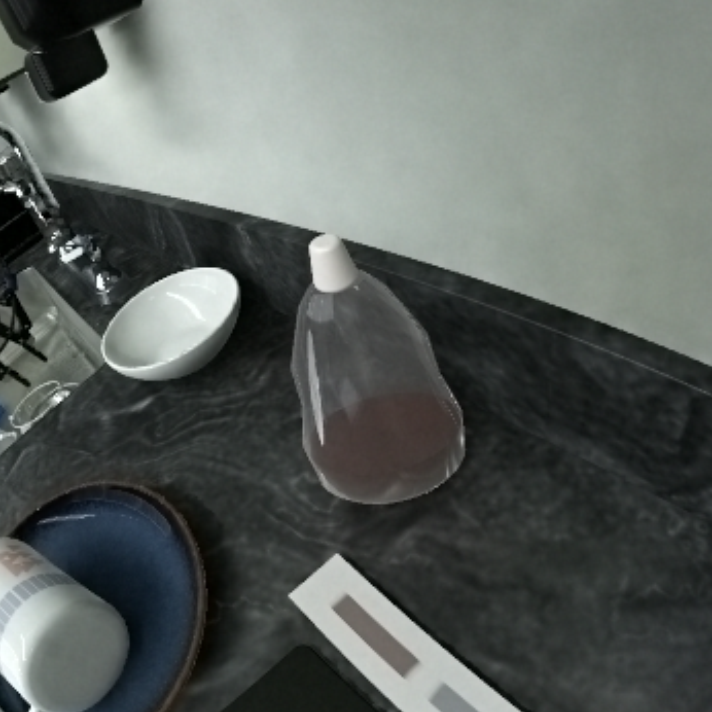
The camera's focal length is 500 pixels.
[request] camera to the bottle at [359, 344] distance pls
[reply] approx. 23.6 cm
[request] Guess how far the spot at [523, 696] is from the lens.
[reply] approx. 21.1 cm
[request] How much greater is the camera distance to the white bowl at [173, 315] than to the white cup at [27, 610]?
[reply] approx. 29.5 cm
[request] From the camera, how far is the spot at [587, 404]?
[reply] approx. 27.1 cm
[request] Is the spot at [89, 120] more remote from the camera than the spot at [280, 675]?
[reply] yes
